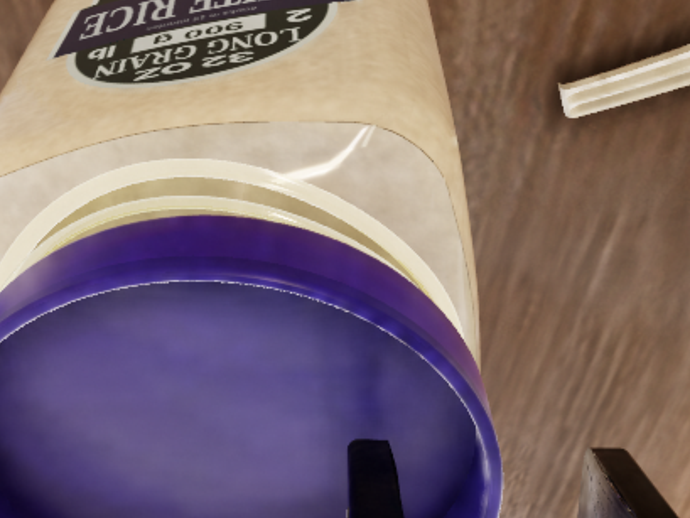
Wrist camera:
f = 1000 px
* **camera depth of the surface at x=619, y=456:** 16.0 centimetres.
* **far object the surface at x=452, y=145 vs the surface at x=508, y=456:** The surface at x=508, y=456.
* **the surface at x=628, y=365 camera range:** 36.4 centimetres.
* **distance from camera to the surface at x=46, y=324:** 15.7 centimetres.
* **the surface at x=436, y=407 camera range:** 16.8 centimetres.
